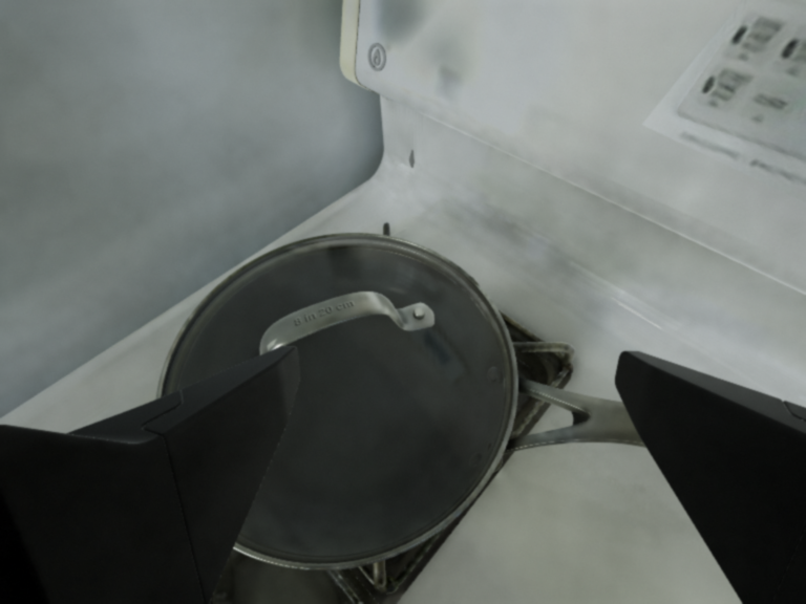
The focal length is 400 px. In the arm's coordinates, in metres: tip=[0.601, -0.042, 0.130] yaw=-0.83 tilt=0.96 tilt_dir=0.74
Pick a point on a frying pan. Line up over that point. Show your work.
Frying pan: at (618, 429)
Where the gripper would land: (437, 463)
Gap right in the picture ≈ 0.089 m
Gap up in the picture ≈ 0.016 m
Picture right, in the arm's axes = (cos(yaw), sin(yaw)) = (cos(-0.83), sin(-0.83)) = (0.675, -0.738)
Picture up, in the arm's axes = (-sin(yaw), cos(yaw)) = (0.738, 0.675)
Move = gap right × picture right + gap up × picture up = 0.089 × (0.675, -0.738) + 0.016 × (0.738, 0.675) = (0.072, -0.055) m
New position = tip + move = (0.601, -0.042) + (0.072, -0.055) = (0.673, -0.097) m
Distance to move = √(0.072² + (-0.055)²) = 0.091 m
Lined up before the move (within 0.02 m)? 0.091 ≥ 0.02, so no
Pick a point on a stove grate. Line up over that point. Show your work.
Stove grate: at (517, 346)
Where the gripper would land: (437, 463)
Gap right in the picture ≈ 0.065 m
Gap up in the picture ≈ 0.099 m
Picture right, in the arm's axes = (cos(yaw), sin(yaw)) = (cos(-0.83), sin(-0.83)) = (0.675, -0.738)
Picture up, in the arm's axes = (-sin(yaw), cos(yaw)) = (0.738, 0.675)
Move = gap right × picture right + gap up × picture up = 0.065 × (0.675, -0.738) + 0.099 × (0.738, 0.675) = (0.117, 0.019) m
New position = tip + move = (0.601, -0.042) + (0.117, 0.019) = (0.718, -0.023) m
Distance to move = √(0.117² + 0.019²) = 0.119 m
Lined up before the move (within 0.02 m)? 0.119 ≥ 0.02, so no
